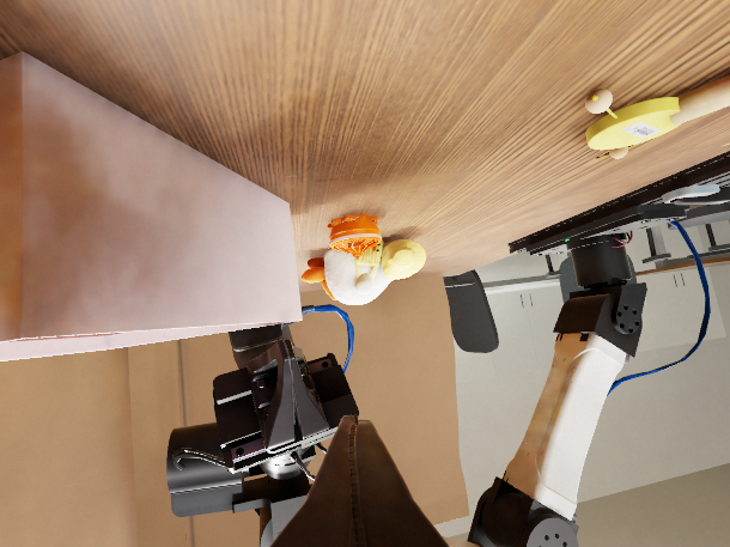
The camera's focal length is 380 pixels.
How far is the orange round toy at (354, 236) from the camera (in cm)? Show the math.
True span ≈ 4.6 cm
Opposite edges: (330, 240), (379, 234)
Span in the image = sqrt((379 - 330)^2 + (240 - 234)^2) = 49 px
Distance = focal length * true span / span in the image = 380 * 4.6 / 49 = 35.7 cm
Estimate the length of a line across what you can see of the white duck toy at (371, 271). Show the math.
True span ≈ 14.8 cm
Opposite edges: (314, 282), (424, 262)
Span in the image = sqrt((424 - 314)^2 + (282 - 262)^2) = 112 px
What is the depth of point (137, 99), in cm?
15.7
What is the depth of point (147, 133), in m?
0.171
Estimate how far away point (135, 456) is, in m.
0.836
